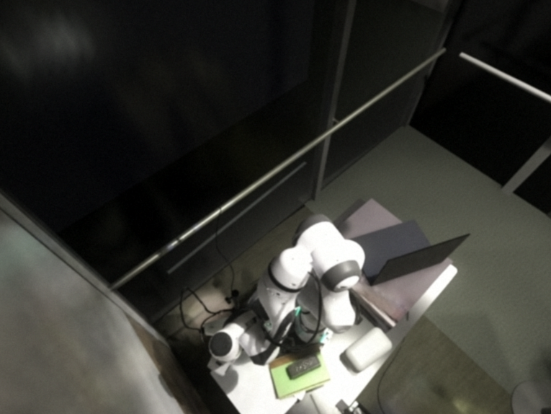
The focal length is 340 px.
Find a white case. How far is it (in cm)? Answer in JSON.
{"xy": [354, 353], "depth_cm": 134.1}
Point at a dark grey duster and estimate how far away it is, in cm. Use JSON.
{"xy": [302, 365], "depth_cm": 131.4}
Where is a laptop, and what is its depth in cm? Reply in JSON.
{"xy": [387, 248], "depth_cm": 154.5}
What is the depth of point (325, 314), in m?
1.073
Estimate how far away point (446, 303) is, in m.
2.419
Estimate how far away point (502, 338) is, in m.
2.284
